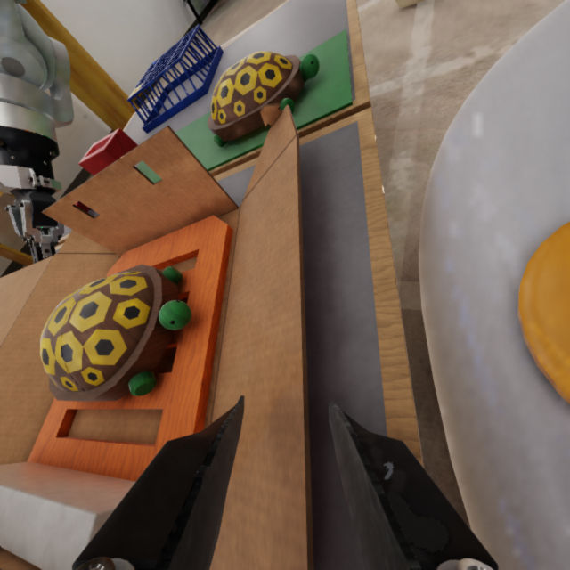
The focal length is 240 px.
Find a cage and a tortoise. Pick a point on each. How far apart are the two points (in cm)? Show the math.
Cage: pixel (163, 67), depth ≈ 45.2 cm
Tortoise: pixel (139, 321), depth ≈ 15.8 cm
Difference across the image ≈ 45.7 cm
Depth difference = 45.2 − 15.8 = 29.4 cm
Straight-line distance = √(difference across the image² + depth difference²) = √(45.7² + 29.4²) = 54.3 cm
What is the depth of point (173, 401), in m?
0.15
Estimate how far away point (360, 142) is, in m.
0.19
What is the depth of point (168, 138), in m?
0.17
